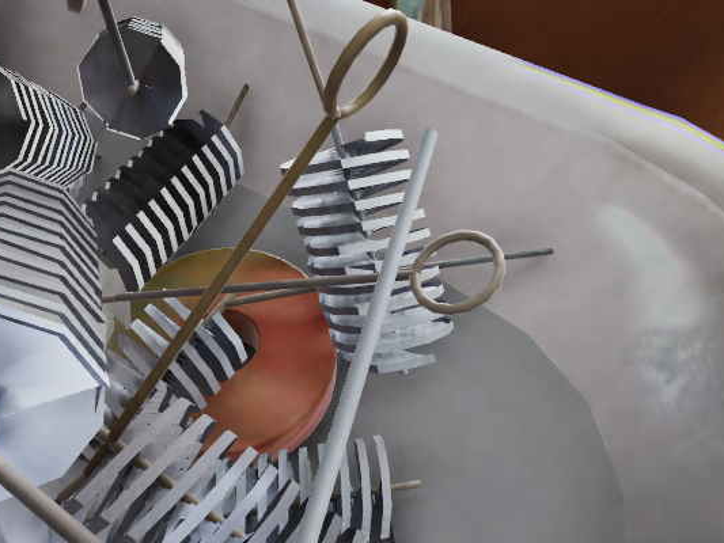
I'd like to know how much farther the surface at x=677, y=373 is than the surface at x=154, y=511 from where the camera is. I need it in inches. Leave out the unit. 2.3
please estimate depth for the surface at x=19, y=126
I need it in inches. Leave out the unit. 3.8
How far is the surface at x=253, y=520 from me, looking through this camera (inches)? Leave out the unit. 4.4
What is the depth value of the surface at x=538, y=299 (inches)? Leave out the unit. 5.7
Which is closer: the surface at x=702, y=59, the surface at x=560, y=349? surface at x=560, y=349
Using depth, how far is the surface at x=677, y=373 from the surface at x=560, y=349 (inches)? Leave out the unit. 0.9
